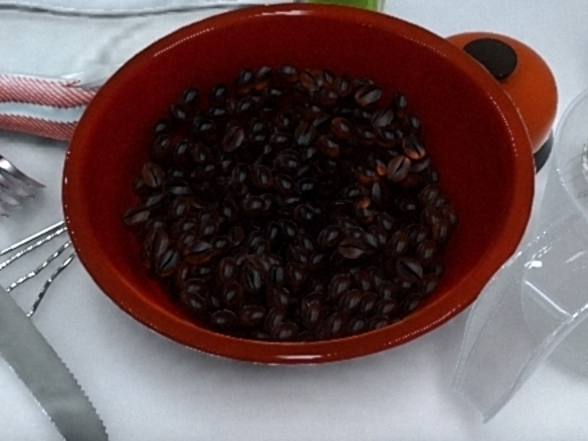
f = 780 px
**Question:** How far does the camera sit from the red handled knife at pixel 42,360? I need it in centimeters. Format: JSON
**Answer:** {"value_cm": 28.5}

**Question:** Tell me how far into the scene the point at 60,293 sits, measured from the camera. I need it in centimeters. Format: JSON
**Answer:** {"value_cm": 30.9}

**Question:** Let me know whether the point at 279,161 is farther from the camera than 70 centimetres. Format: JSON
**Answer:** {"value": false}

**Question:** How far off is the red handled knife at pixel 42,360 from the point at 124,73? I need it in centimeters. Format: JSON
**Answer:** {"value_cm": 11.2}

